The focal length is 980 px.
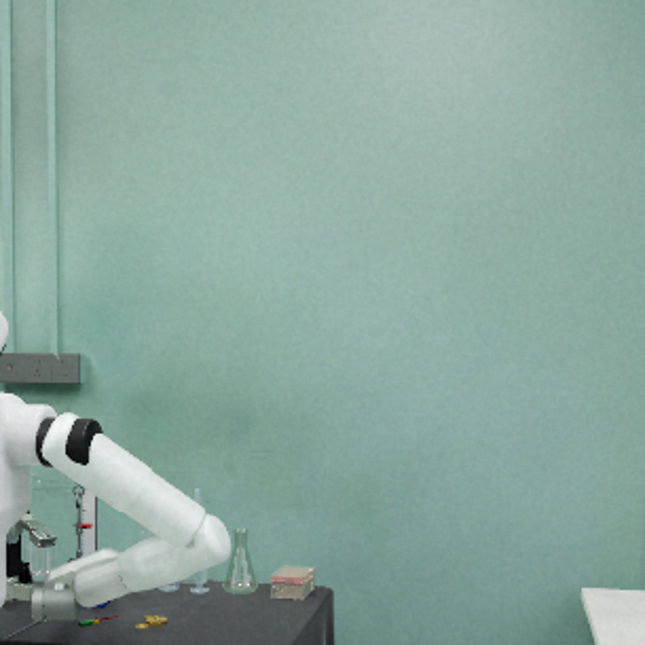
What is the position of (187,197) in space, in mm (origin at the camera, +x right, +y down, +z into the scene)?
(-370, -336, 2733)

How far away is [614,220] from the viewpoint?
2527 mm

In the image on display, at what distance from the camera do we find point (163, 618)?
2.025 metres

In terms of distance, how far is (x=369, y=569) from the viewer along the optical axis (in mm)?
2609

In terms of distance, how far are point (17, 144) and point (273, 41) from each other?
2.552ft

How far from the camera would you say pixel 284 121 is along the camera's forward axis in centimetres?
269.0

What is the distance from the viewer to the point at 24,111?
2827 millimetres

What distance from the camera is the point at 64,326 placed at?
278.8 centimetres

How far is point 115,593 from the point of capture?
171.0 centimetres

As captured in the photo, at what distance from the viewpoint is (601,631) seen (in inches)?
81.67

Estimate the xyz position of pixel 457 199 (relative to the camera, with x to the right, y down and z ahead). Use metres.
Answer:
(0.350, -0.313, 2.600)

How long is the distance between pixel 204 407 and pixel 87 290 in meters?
0.467

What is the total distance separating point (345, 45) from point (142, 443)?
3.939 feet

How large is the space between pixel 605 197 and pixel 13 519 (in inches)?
65.11

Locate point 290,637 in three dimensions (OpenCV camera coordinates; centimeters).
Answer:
(-6.4, 63.5, 193.0)

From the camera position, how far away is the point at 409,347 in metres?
2.610
